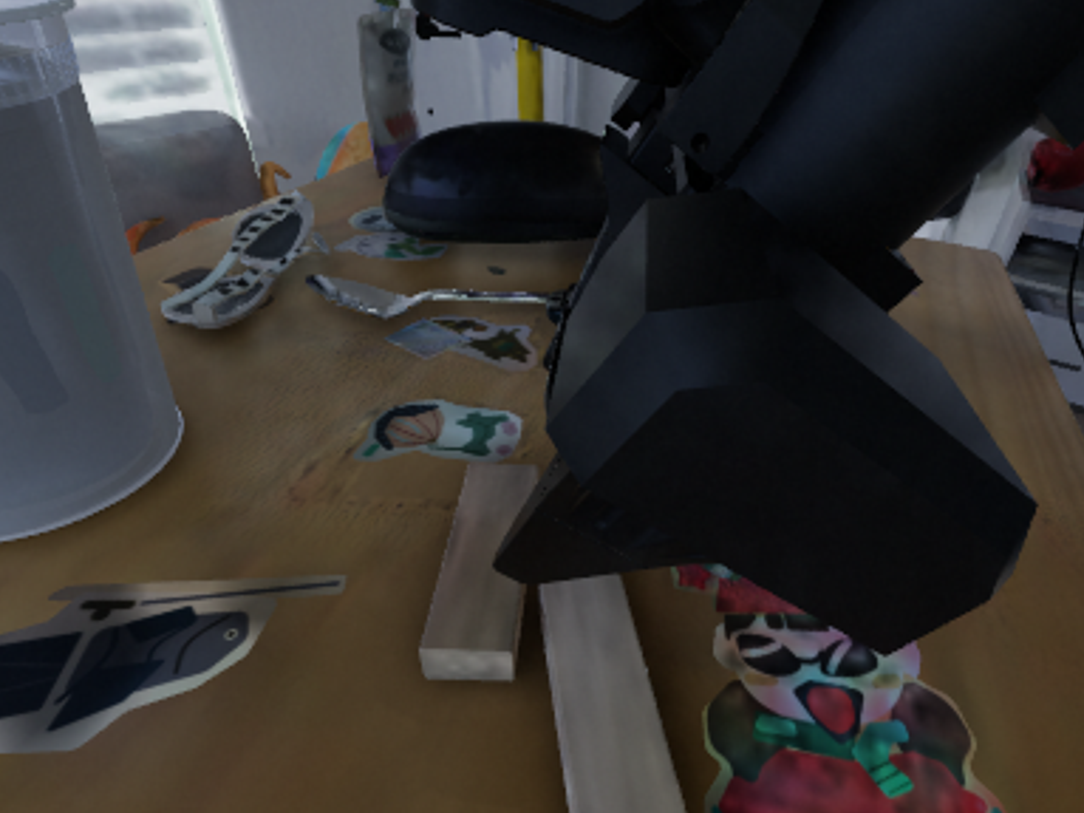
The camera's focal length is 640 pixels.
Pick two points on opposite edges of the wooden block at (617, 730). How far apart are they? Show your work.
Physical size ~ 2.6 cm
Edges: (557, 740), (662, 724)
Size in pixels = sqrt((662 - 557)**2 + (740 - 724)**2) = 106 px
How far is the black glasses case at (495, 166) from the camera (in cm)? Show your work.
Physical size ~ 7.1 cm
Edges: (495, 121), (495, 243)
Size in pixels = 243 - 121 = 122 px
Distance = focal length * physical size / size in pixels = 640 * 7.1 / 122 = 37.2 cm
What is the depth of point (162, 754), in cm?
15.5
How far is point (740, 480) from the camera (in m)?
0.067
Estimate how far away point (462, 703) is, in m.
0.171
